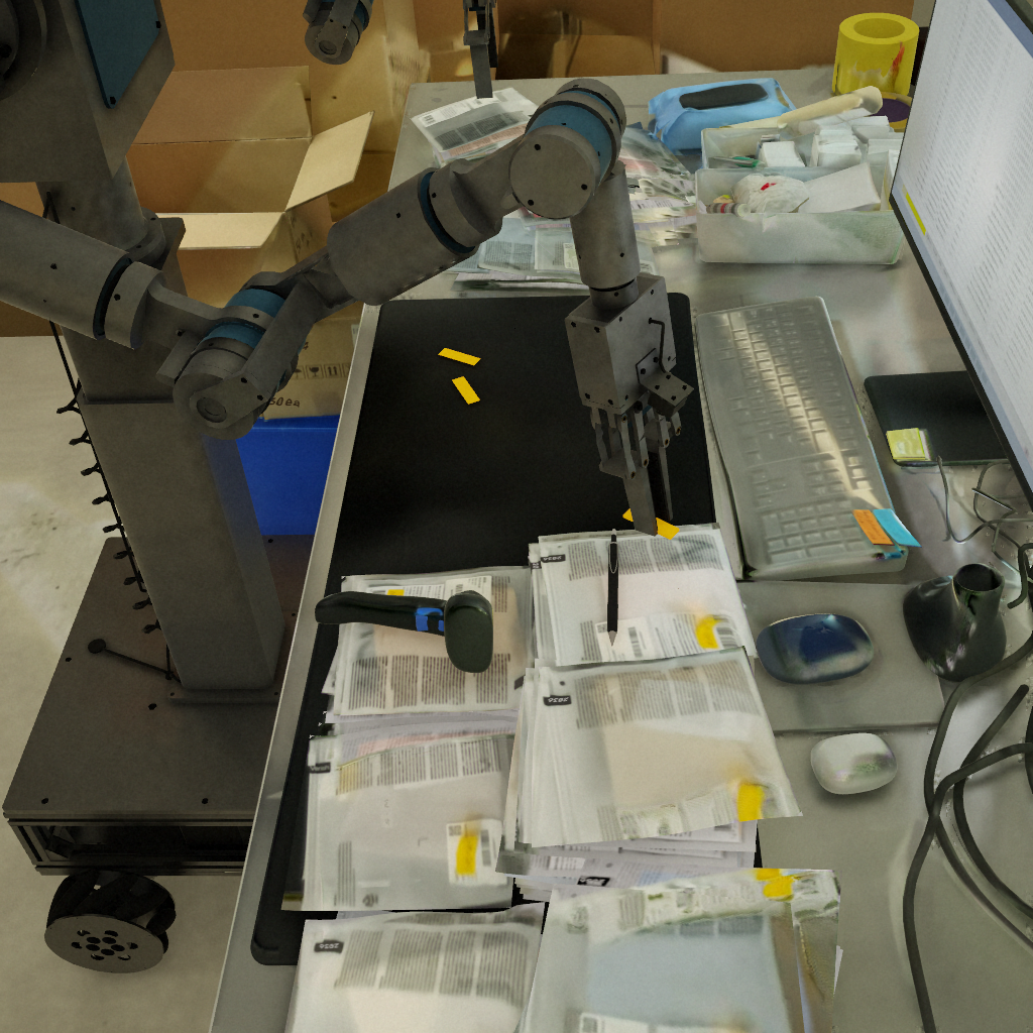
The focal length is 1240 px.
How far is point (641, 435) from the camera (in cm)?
102.3
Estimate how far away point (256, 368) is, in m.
0.92
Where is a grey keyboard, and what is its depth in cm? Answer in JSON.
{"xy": [795, 492], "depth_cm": 126.9}
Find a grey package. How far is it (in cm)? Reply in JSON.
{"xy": [483, 119], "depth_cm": 184.4}
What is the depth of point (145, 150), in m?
2.03
